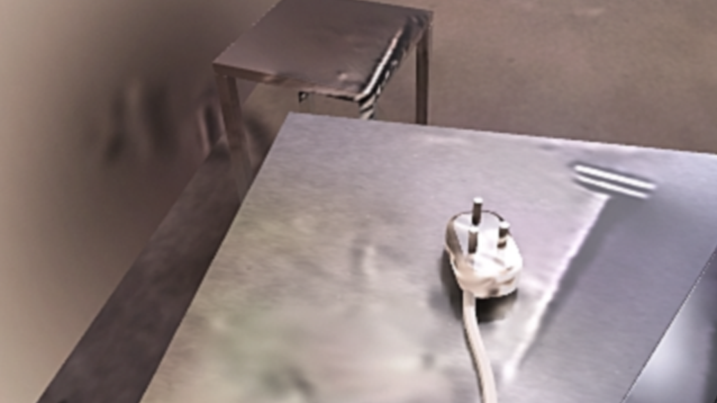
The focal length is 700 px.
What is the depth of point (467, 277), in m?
0.449
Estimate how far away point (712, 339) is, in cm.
38.6
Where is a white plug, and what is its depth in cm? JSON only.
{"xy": [490, 270], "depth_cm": 44.6}
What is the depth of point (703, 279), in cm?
41.9
